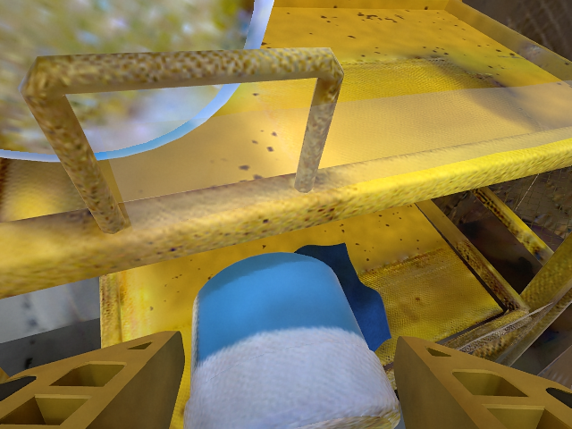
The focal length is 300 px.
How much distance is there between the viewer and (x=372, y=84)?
0.142 meters

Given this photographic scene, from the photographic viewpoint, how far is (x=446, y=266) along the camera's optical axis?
26.1 cm

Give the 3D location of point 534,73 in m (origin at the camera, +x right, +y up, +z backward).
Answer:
(0.149, 0.084, -0.178)

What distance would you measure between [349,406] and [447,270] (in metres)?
0.233

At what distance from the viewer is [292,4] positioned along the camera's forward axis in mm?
195

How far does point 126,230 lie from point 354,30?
0.186 meters

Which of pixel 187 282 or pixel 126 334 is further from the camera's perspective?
pixel 187 282

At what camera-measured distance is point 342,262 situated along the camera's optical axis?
242 mm

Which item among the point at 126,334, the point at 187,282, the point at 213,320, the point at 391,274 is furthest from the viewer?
the point at 391,274

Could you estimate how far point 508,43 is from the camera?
0.200 metres

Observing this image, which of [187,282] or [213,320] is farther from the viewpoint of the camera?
[187,282]

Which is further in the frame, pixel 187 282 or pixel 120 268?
pixel 187 282

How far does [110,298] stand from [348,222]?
0.652 feet

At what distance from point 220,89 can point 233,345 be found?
60 millimetres

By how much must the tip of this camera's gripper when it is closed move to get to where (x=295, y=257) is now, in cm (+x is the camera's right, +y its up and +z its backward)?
(0.2, 2.6, -0.6)

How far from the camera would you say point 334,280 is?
0.101 metres

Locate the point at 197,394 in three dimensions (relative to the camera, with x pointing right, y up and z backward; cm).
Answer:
(-2.2, -4.4, -7.3)

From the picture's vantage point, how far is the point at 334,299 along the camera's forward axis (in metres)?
0.090

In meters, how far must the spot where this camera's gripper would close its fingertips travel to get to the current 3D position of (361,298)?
0.149

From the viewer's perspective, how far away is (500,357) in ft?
0.942

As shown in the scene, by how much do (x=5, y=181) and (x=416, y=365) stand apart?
4.63 inches

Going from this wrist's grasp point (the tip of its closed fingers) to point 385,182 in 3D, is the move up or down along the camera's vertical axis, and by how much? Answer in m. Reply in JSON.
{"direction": "up", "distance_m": 0.048}

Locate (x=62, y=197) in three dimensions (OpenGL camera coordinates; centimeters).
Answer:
(-5.9, 0.4, -7.9)

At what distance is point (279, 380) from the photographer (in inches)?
2.56

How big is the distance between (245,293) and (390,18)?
0.720ft

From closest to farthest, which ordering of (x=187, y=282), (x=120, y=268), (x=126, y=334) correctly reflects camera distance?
(x=120, y=268) → (x=126, y=334) → (x=187, y=282)

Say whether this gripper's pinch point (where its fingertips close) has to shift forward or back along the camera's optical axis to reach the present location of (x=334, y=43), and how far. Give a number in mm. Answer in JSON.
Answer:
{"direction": "forward", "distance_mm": 77}
